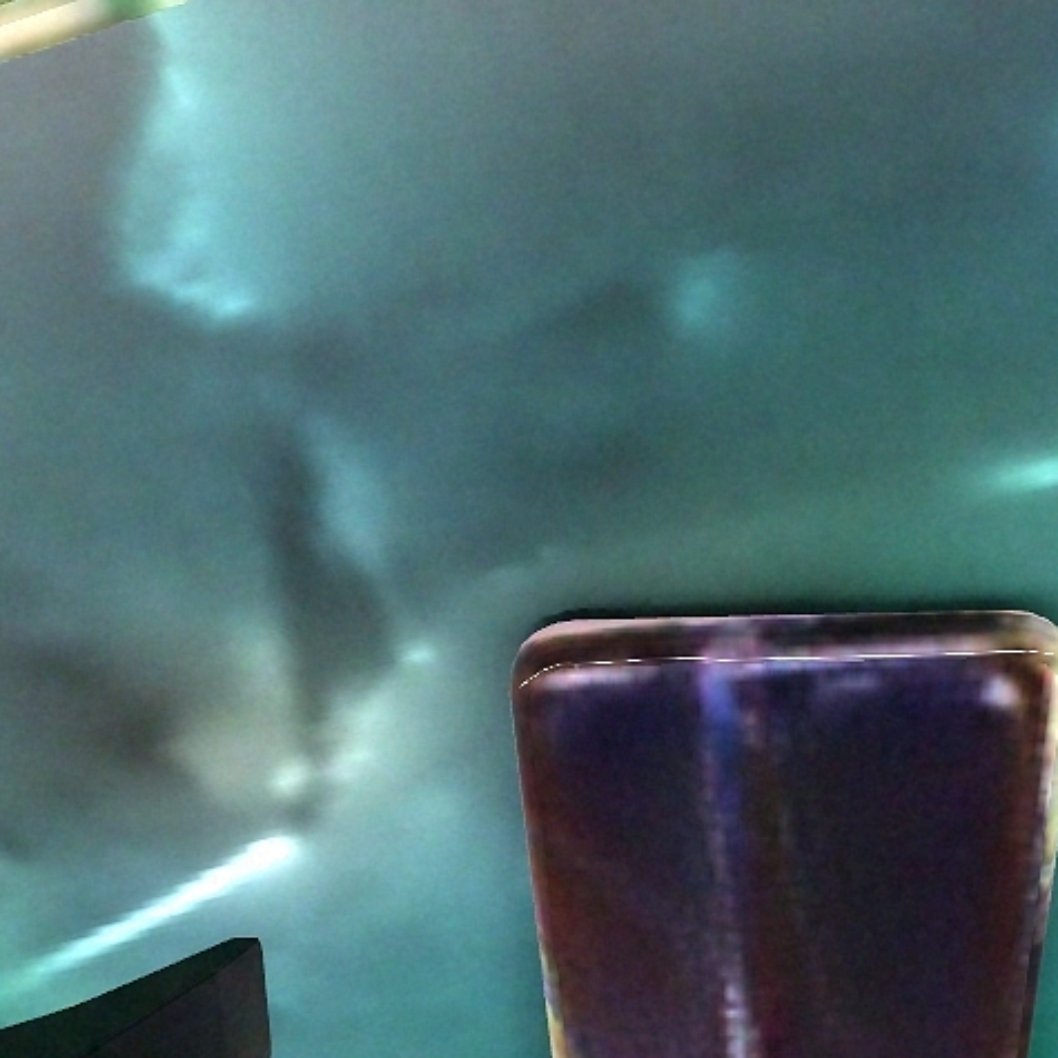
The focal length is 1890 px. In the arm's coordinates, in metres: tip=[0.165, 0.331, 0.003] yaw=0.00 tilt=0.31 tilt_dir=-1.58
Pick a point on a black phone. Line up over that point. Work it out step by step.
Black phone: at (811, 796)
Where the gripper would land: (716, 582)
Error right in the picture ≈ 0.012 m
Error up in the picture ≈ -0.028 m
Picture right, in the arm's axes = (cos(yaw), sin(yaw)) = (cos(0.00), sin(0.00)) = (1.000, 0.000)
Picture up, in the arm's axes = (-sin(yaw), cos(yaw)) = (0.000, 1.000)
Move = error right · picture right + error up · picture up = 0.012 · (1.000, 0.000) + (-0.028) · (0.000, 1.000) = (0.012, -0.028) m
Goal = tip + move = (0.165, 0.331) + (0.012, -0.028) = (0.177, 0.303) m
Distance to move = √(0.012² + (-0.028)²) = 0.030 m
Lined up already (within 0.02 m)? 0.030 ≥ 0.02, so no
